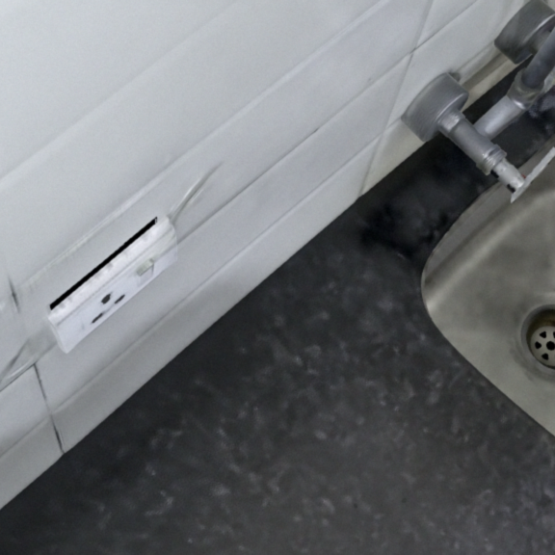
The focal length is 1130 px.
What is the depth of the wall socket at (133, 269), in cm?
88.0
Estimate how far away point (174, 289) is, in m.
1.044
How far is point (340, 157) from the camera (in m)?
1.137
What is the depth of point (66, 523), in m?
1.154
